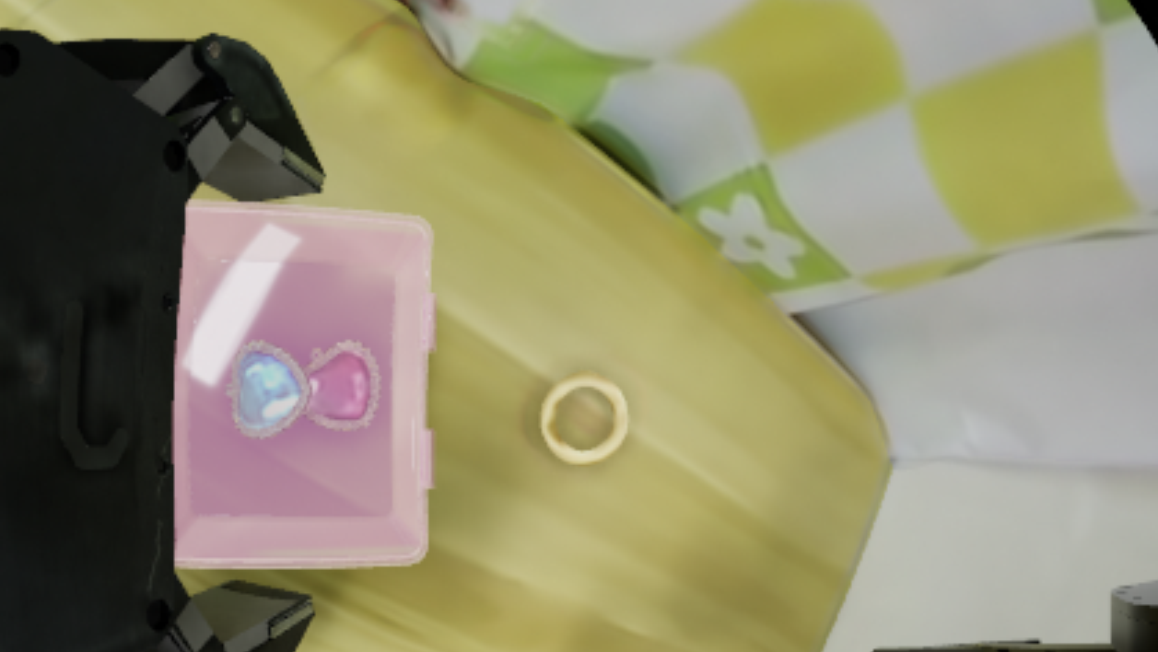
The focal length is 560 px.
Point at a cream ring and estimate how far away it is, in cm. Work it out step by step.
Position in the image: (612, 443)
Endpoints: (584, 370), (584, 466)
Size in the image = 466 - 370 = 96 px
True size ≈ 4.0 cm
Depth = focal length · true size / size in the image = 560 · 4.0 / 96 = 23.3 cm
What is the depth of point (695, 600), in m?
0.26
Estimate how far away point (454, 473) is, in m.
0.21
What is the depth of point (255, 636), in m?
0.10
